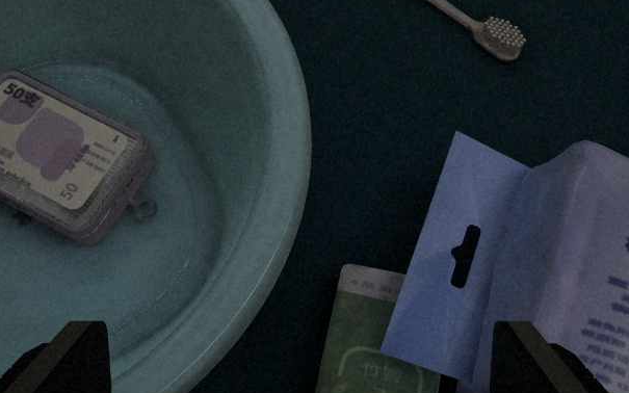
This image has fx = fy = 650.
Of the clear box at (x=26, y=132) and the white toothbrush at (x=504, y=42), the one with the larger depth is the white toothbrush.
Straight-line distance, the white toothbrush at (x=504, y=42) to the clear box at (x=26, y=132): 25 cm.
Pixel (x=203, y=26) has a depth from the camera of 30 cm.
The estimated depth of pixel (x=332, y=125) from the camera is 35 cm.
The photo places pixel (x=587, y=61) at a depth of 37 cm.
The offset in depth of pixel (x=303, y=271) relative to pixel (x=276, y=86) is 6 cm.
